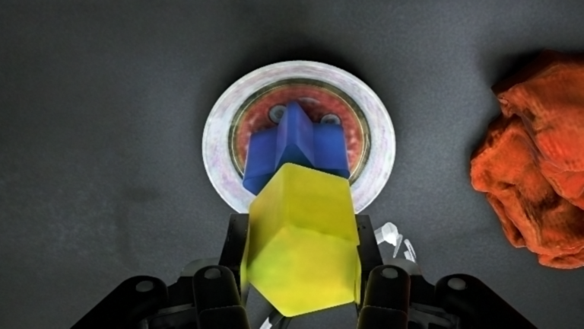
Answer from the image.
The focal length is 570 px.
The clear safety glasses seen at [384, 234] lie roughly 8.9 cm from the fingertips.
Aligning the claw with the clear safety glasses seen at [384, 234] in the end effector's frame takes 4.4 cm right and 3.7 cm down.
